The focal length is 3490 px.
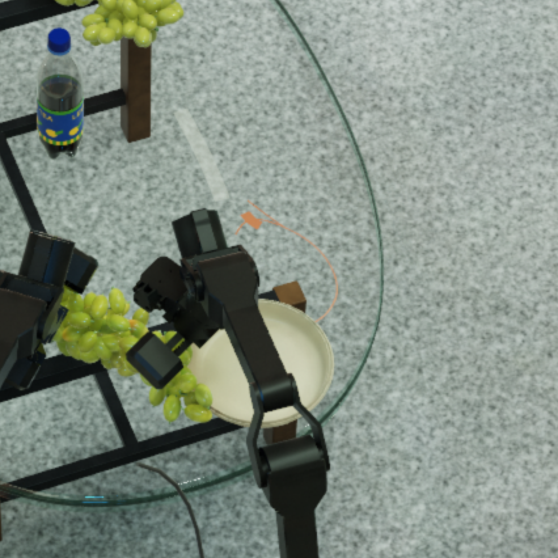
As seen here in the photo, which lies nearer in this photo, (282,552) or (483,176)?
(282,552)

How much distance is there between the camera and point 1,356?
405.8 centimetres

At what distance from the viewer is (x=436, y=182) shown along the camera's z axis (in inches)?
201.87

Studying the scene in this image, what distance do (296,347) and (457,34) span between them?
959 mm

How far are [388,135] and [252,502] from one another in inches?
26.40

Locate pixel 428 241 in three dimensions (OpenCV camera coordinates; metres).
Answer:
(0.218, -0.054, 5.066)

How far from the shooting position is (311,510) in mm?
3994

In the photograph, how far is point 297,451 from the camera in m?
3.951

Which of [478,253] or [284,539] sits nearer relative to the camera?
[284,539]

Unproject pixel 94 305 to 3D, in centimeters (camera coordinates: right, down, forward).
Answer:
(-22.8, 3.3, 432.4)

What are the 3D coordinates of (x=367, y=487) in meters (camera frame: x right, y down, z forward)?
(0.122, 0.289, 4.821)

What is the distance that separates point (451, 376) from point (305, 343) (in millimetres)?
495

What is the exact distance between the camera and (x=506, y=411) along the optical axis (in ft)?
16.080

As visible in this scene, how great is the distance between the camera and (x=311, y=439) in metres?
3.963

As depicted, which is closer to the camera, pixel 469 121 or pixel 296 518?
pixel 296 518

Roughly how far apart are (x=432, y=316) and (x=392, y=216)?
0.183m

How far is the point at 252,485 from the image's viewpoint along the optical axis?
189.61 inches

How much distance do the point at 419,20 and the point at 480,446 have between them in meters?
0.766

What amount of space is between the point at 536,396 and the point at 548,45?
0.637 meters

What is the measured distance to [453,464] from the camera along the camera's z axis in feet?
15.906

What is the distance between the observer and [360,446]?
15.944 ft
